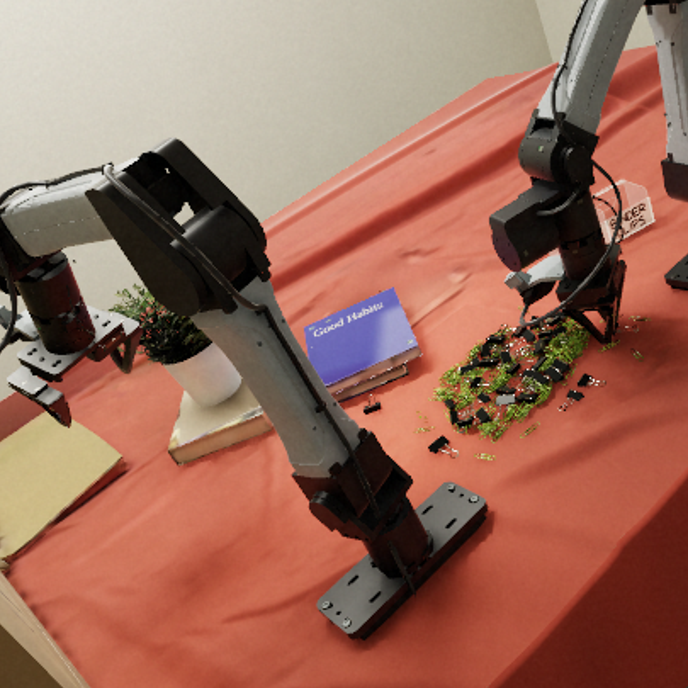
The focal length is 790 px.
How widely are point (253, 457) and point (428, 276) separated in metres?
0.465

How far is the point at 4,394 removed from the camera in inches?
91.42

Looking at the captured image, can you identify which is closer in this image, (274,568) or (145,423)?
(274,568)

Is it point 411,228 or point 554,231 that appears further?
point 411,228

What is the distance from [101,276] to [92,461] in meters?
1.209

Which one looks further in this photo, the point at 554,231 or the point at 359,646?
the point at 554,231

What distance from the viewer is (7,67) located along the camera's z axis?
7.112ft

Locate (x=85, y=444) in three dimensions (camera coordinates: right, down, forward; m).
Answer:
(-0.427, 0.167, 1.361)

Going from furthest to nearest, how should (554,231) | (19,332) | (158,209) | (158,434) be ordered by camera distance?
(158,434)
(19,332)
(554,231)
(158,209)

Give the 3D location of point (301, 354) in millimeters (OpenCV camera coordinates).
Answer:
(-37, 9, 722)

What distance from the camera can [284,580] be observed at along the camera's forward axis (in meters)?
0.895

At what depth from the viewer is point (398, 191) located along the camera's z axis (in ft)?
5.544

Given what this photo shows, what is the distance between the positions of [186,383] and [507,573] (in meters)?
0.627

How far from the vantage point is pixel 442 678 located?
69.2cm

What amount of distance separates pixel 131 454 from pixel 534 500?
0.716 metres

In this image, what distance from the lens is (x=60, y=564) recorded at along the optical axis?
112.0cm

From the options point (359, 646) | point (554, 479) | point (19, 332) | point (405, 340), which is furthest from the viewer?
point (405, 340)

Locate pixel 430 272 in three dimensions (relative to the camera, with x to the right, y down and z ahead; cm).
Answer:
(15.5, -12.6, 139.1)

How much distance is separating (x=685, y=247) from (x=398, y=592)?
67.4 cm

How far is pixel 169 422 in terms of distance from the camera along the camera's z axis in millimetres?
1337

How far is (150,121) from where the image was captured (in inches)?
94.06

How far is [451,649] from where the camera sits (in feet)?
2.355

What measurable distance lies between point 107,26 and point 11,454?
134.9 cm
